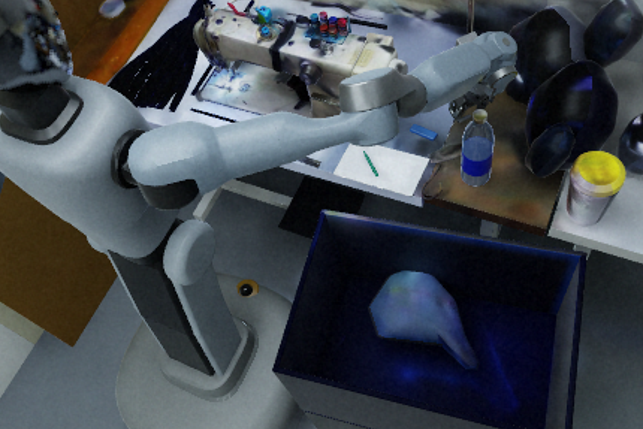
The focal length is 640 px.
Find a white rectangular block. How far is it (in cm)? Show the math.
Position in the image: (400, 178)
Edges: (342, 155), (419, 177)
Size in pixels = sqrt((419 - 342)**2 + (177 - 155)**2) = 80 px
Actual size ~ 20.0 cm
Depth = focal length * actual size / size in pixels = 640 * 20.0 / 80 = 160.0 cm
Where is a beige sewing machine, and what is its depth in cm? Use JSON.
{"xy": [254, 73], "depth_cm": 181.1}
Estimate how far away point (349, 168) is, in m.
1.577
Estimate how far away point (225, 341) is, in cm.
171.3
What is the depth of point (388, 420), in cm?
150.4
